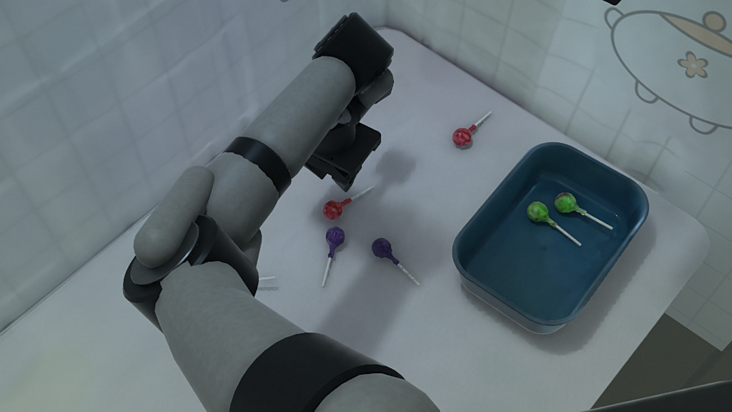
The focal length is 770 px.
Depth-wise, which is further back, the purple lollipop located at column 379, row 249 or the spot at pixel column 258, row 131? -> Looks like the purple lollipop located at column 379, row 249.
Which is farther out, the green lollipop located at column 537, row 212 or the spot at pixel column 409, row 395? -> Probably the green lollipop located at column 537, row 212.
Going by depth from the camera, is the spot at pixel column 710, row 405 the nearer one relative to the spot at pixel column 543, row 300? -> Yep
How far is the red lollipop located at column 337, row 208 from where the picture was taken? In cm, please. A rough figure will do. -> The depth is 101 centimetres.
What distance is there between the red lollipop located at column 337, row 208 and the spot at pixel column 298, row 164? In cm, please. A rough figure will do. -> Just about 34 centimetres.
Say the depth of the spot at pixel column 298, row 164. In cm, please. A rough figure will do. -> The spot at pixel column 298, row 164 sits about 68 centimetres away.
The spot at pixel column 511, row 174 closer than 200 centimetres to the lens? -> Yep
